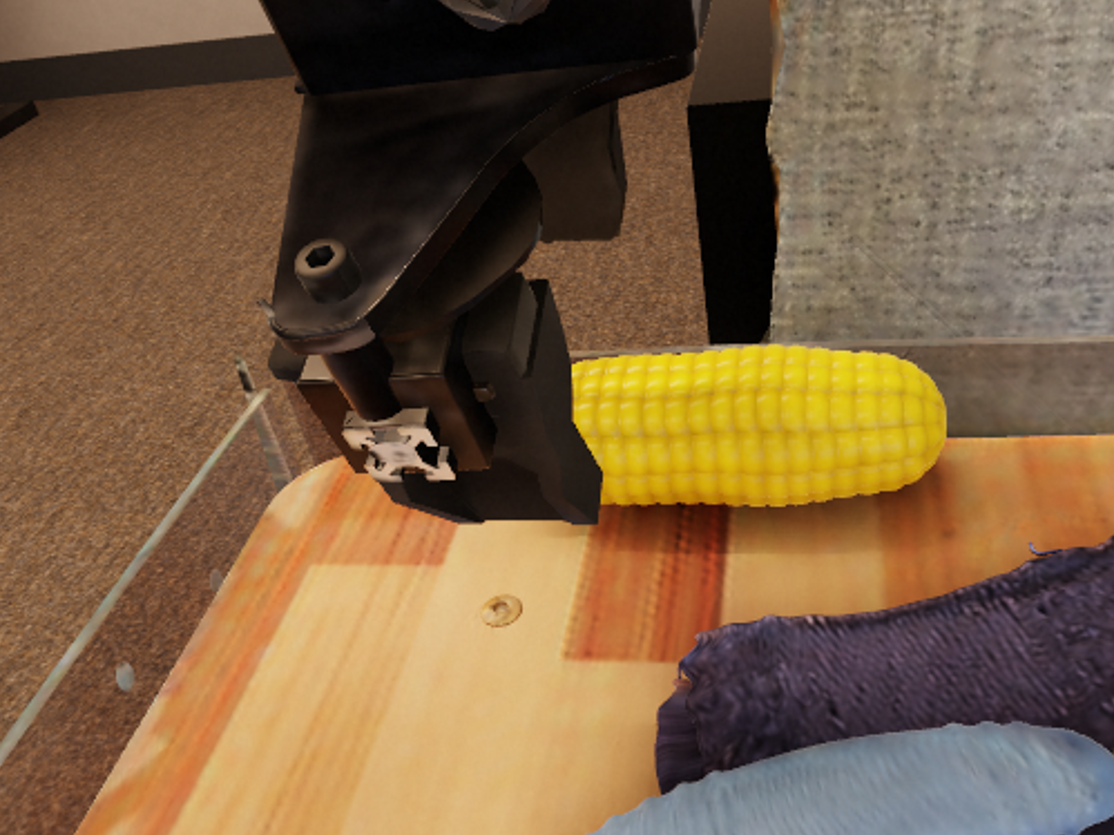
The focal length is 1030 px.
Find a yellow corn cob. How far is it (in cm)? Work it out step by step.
Position in the image: (894, 425)
Opposite edges: (754, 346), (766, 504)
Size in pixels = sqrt((766 - 754)**2 + (504 - 346)**2) = 158 px
True size ~ 3.2 cm
Depth = focal length * true size / size in pixels = 1030 * 3.2 / 158 = 20.9 cm
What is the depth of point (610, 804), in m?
0.164
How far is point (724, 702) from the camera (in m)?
0.168
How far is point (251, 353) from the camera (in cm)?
138.8
